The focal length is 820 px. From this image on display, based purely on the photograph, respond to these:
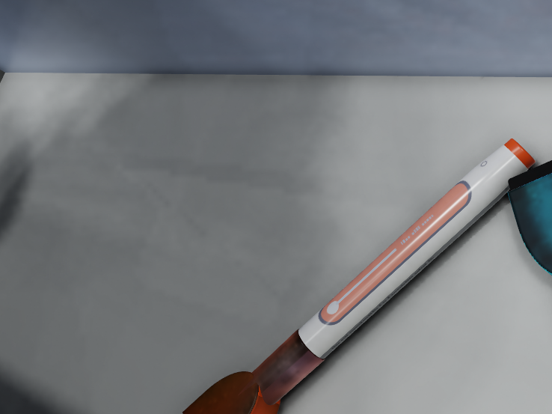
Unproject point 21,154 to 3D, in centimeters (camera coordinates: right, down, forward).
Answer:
(-12.1, -2.5, 38.8)

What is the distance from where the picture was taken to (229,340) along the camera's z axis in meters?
0.25

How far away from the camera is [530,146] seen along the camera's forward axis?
0.21 m

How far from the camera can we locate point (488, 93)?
0.729 ft

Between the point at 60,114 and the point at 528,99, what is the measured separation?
234 millimetres

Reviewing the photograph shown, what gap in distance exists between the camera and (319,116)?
262 mm

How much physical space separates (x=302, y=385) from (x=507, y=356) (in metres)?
0.06

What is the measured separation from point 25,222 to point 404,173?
195mm

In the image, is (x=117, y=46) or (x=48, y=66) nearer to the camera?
(x=117, y=46)

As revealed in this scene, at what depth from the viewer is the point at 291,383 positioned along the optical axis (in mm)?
216

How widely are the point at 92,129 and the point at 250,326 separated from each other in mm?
148

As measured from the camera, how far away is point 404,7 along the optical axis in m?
0.20

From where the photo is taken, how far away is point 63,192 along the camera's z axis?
347mm

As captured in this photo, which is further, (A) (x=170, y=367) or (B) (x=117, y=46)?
(B) (x=117, y=46)

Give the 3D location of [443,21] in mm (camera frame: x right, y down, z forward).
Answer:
(41, -46, 203)

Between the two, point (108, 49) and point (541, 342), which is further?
point (108, 49)

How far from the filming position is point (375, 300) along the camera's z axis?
20.8cm

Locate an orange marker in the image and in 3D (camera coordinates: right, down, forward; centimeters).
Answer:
(291, 363), at (0.4, 4.1, 21.3)
